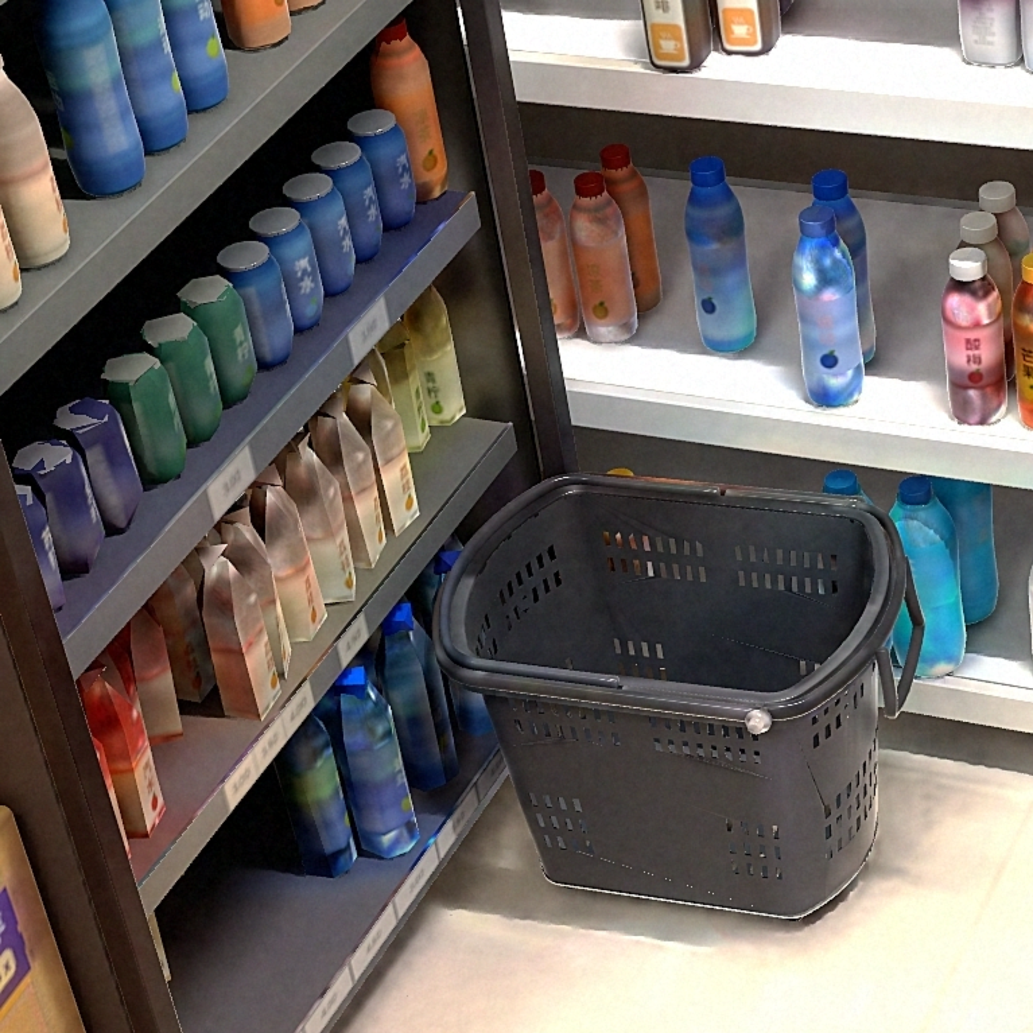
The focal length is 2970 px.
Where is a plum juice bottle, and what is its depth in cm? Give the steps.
Location: (969, 356)
Opposite edges: (966, 247), (980, 425)
Size in the image = sqrt((980 - 966)**2 + (425 - 247)**2) = 179 px
Physical size ~ 20.4 cm
Distance from the camera = focal length * physical size / size in the image = 2970 * 20.4 / 179 = 338.5 cm
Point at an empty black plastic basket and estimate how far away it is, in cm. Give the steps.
Location: (637, 785)
Opposite edges: (638, 896), (699, 482)
Size in the image = sqrt((699 - 638)**2 + (896 - 482)**2) = 418 px
Physical size ~ 47.5 cm
Distance from the camera = focal length * physical size / size in the image = 2970 * 47.5 / 418 = 337.5 cm
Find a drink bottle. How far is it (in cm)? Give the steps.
Location: (595, 229)
Opposite edges: (587, 172), (615, 342)
Size in the image = sqrt((615 - 587)**2 + (342 - 172)**2) = 172 px
Physical size ~ 21.0 cm
Distance from the camera = focal length * physical size / size in the image = 2970 * 21.0 / 172 = 362.6 cm
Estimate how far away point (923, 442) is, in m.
3.26
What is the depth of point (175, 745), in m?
3.02
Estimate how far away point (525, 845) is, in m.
3.51
